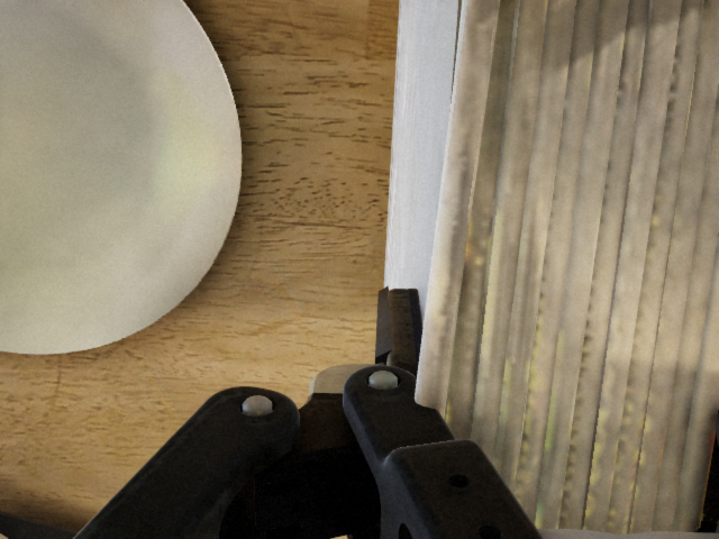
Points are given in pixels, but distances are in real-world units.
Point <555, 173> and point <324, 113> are 0.222 m apart.
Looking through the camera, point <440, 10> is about 0.139 m away.
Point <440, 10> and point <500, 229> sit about 0.049 m from each other.
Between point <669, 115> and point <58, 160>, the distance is 0.267 m.
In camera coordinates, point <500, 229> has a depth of 0.110 m.
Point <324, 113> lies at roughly 0.321 m from the camera.
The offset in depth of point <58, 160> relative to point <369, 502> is 0.199 m.
